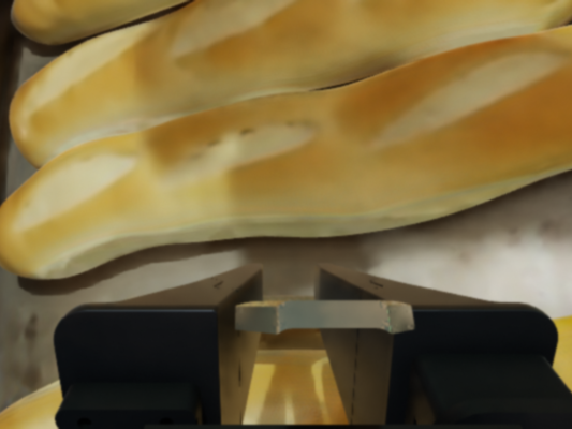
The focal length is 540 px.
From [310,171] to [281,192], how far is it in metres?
0.02

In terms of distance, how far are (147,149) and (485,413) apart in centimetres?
24.4

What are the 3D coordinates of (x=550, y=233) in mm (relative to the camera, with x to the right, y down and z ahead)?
(127, 9, 265)

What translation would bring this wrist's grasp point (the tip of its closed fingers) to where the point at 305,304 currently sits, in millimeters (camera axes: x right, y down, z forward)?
(-1, -11, -124)

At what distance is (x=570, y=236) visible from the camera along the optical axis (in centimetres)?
26.2

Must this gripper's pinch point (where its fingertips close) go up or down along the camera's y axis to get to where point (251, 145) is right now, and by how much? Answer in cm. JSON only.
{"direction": "up", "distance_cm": 5.5}

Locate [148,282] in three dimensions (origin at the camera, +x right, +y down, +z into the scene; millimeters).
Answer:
(-86, 42, 334)

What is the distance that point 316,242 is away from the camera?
11.97 inches

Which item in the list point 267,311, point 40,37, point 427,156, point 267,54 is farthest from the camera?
point 40,37

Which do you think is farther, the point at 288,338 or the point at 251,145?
the point at 251,145

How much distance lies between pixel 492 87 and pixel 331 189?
0.08m

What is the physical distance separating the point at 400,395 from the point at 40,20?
1.329ft

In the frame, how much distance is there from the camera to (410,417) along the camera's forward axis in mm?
98

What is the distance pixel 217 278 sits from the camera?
0.13 meters

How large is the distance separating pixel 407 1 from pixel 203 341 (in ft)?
0.78

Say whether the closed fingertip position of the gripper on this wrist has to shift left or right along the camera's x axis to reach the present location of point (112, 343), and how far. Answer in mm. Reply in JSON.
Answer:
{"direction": "left", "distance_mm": 33}

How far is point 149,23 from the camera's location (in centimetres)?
32.5

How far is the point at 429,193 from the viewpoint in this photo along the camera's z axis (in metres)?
0.26

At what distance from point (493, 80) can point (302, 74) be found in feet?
0.34

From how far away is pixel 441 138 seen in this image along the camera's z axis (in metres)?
0.25

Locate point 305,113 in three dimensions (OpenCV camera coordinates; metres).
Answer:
(0.010, -0.053, 0.280)

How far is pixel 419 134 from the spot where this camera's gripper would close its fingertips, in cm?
11.5

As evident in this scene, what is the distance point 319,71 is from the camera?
0.978 ft

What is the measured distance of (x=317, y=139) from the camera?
270mm

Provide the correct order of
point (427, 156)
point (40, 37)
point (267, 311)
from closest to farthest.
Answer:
point (267, 311) < point (427, 156) < point (40, 37)

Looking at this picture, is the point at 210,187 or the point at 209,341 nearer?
the point at 209,341

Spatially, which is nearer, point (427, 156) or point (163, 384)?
point (163, 384)
